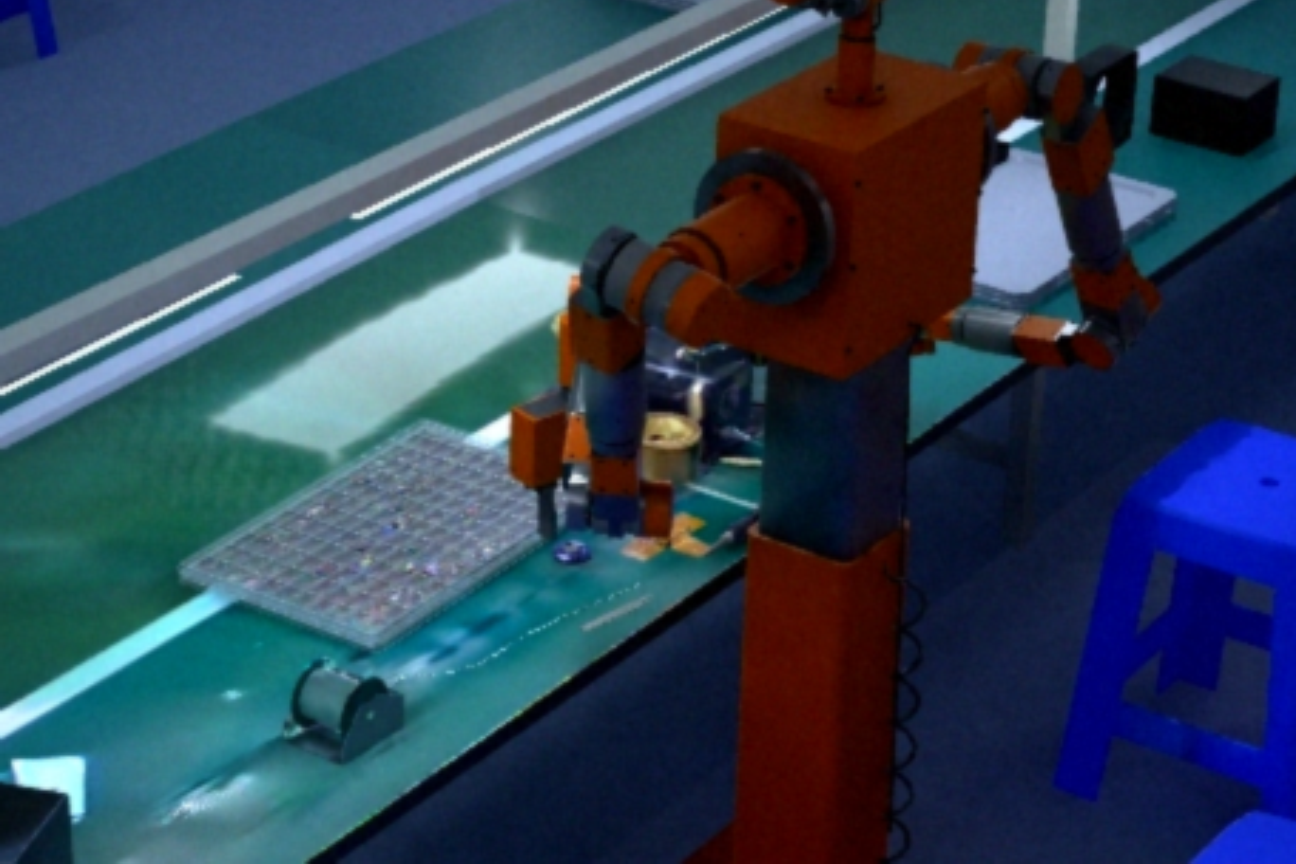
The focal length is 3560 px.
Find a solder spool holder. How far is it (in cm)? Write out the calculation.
Location: (328, 729)
Opposite edges: (293, 695), (392, 734)
Apparent size = √((392 - 293)² + (734 - 695)²) = 106 px
Actual size ≈ 11.5 cm
Distance = focal length × actual size / apparent size = 3560 × 11.5 / 106 = 386.2 cm
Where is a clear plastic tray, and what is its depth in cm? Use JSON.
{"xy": [308, 595], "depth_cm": 406.8}
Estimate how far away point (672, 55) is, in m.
4.113
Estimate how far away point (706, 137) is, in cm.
548.0
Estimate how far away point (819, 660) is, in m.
3.985
